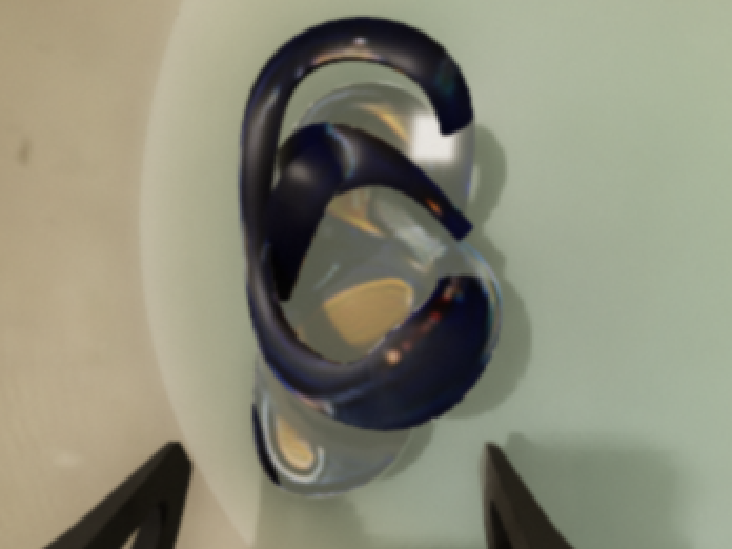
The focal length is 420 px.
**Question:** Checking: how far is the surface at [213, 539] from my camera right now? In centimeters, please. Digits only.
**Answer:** 14.2

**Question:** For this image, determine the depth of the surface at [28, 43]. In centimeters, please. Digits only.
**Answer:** 13.2

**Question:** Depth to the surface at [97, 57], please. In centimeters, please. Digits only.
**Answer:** 13.9

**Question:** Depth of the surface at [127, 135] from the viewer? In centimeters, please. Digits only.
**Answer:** 14.7

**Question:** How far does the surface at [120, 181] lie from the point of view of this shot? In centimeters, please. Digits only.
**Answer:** 14.9

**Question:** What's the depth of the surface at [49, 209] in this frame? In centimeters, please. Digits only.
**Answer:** 14.2

